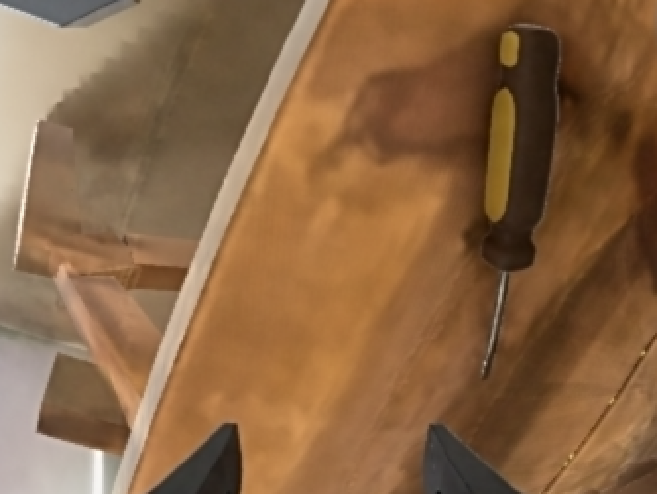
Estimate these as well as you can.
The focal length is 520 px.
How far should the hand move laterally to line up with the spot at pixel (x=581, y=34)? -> The sideways correction needed to align the end effector with the spot at pixel (x=581, y=34) is 0.092 m to the right.
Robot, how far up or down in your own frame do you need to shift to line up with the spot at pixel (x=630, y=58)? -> In the tool frame, the spot at pixel (x=630, y=58)'s up/down displacement from the approach line is 0.084 m up.
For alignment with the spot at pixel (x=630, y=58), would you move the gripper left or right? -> Horizontally, the spot at pixel (x=630, y=58) is offset from the gripper to the right.
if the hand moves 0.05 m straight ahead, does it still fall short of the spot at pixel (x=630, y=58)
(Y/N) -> Y
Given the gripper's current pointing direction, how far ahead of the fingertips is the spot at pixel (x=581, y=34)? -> The remaining forward travel before the fingers are even with the spot at pixel (x=581, y=34) is 0.101 m.
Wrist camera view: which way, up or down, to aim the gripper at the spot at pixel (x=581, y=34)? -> To be aimed dead at the spot at pixel (x=581, y=34), I should move in my camera view up.
